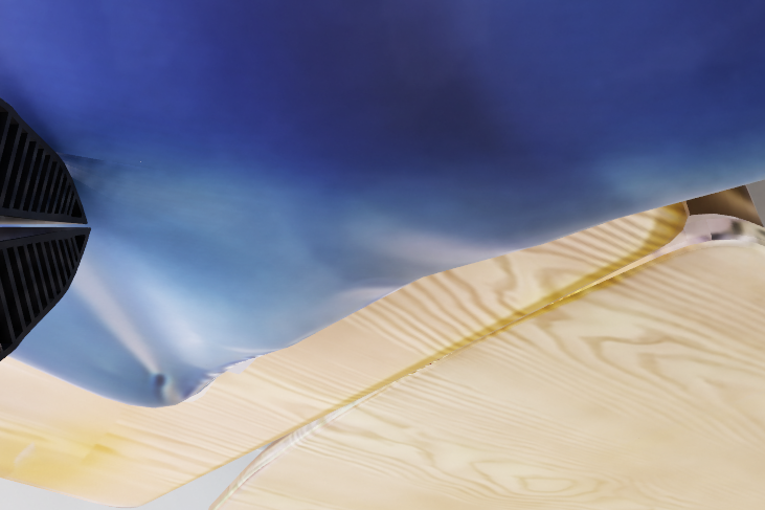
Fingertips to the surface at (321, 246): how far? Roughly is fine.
3 inches.
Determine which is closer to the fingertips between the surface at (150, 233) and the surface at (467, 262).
The surface at (150, 233).
